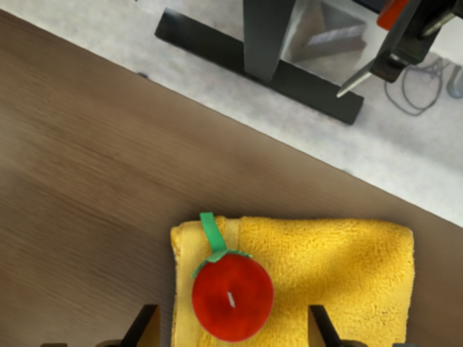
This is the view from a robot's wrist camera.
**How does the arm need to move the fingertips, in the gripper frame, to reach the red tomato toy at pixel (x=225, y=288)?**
Travel 0.005 m to the left, 0.010 m up and 0.010 m forward.

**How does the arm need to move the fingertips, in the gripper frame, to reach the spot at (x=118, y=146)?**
Travel 0.089 m to the left, 0.090 m up and 0.076 m forward.

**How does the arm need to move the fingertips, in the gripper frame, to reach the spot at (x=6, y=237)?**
Travel 0.177 m to the left, 0.021 m up and 0.076 m forward.

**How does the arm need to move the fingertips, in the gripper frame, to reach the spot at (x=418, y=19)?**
Travel 0.116 m to the right, 0.171 m up and 0.044 m forward.

